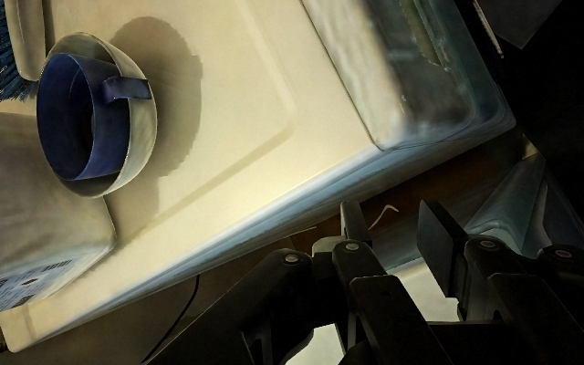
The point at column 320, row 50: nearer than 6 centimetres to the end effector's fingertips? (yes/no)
No
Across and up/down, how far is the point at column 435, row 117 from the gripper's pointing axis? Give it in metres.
Right by 0.060 metres / up by 0.018 metres
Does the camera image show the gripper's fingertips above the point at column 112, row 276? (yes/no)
Yes
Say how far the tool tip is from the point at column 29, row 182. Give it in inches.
~13.5 inches
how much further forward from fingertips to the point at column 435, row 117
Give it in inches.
~5.3 inches
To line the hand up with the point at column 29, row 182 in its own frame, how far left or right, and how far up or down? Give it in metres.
Left by 0.281 metres / down by 0.052 metres
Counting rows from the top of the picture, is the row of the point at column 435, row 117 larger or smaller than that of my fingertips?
Smaller
